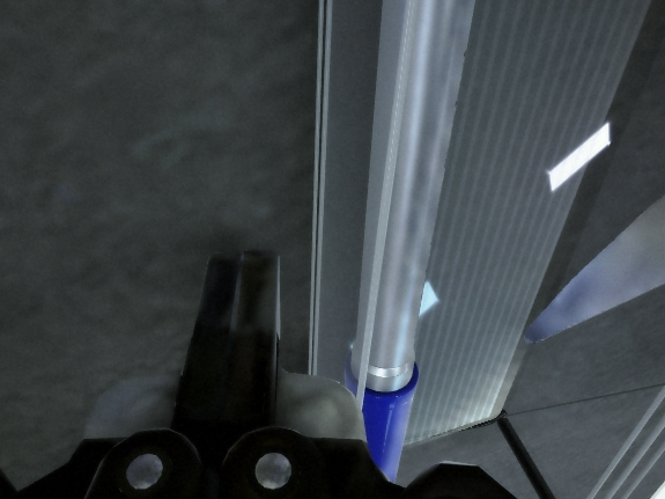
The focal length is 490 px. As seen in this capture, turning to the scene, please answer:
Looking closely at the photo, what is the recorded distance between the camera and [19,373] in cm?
11.4

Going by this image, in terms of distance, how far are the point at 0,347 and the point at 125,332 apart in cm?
2.8

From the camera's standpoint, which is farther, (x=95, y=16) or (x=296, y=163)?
(x=296, y=163)

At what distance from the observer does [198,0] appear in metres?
0.080

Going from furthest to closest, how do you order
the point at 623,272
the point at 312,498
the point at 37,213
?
the point at 623,272 → the point at 37,213 → the point at 312,498

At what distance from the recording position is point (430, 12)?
65 mm

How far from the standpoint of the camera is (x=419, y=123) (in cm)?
7.4

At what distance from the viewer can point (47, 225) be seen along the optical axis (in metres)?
0.095

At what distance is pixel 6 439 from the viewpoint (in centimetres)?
12.6

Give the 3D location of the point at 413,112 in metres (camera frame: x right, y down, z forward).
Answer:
(0.012, -0.020, 0.073)

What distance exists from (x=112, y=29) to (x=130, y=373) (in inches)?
3.33

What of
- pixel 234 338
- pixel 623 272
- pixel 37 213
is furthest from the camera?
pixel 623 272

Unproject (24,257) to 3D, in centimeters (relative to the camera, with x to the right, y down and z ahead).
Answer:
(-6.5, 0.2, 9.8)

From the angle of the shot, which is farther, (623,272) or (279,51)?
(623,272)

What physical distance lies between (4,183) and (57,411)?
68 mm

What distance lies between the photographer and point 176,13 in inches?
3.16

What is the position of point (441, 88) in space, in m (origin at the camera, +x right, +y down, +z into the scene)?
(0.016, -0.023, 0.072)

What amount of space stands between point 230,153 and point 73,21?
0.035 meters

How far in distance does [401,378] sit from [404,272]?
0.030 m

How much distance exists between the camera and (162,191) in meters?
0.098

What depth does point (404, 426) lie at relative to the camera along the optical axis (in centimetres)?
12.1

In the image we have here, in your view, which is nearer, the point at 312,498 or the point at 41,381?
the point at 312,498

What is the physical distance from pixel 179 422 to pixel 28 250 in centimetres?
6.1
